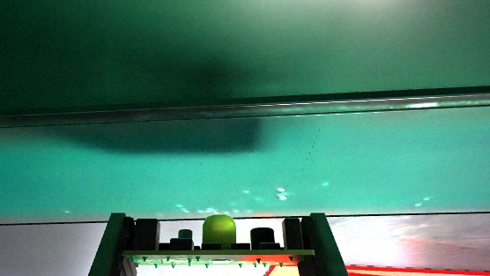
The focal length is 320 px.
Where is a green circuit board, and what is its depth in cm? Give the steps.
Location: (222, 233)
Endpoints: (218, 214), (218, 265)
Apparent span = 265 - 214 = 51 px
True span ≈ 1.7 cm
Depth = focal length · true span / apparent span = 320 · 1.7 / 51 = 10.7 cm
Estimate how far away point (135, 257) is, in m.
0.100
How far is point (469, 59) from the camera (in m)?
0.119
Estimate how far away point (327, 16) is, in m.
0.107
